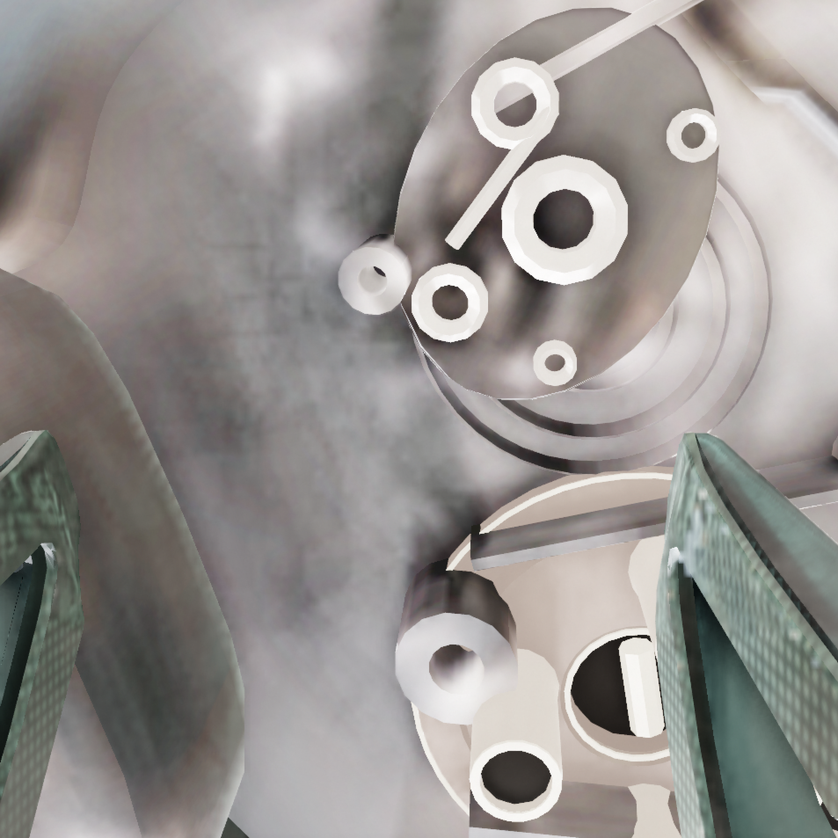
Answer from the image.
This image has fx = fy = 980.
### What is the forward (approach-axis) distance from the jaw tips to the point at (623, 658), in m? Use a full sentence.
In the pointing direction, the distance still to close between the jaws and the point at (623, 658) is 0.043 metres.

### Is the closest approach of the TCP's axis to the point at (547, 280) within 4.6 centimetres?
yes

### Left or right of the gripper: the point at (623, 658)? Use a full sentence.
Relative to the gripper, the point at (623, 658) is on the right.

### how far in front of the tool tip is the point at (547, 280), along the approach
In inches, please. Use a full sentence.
In the pointing direction, the distance still to close between the jaws and the point at (547, 280) is 2.7 inches.

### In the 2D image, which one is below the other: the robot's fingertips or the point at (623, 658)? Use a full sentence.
In the 2D image, the point at (623, 658) is below the robot's fingertips.

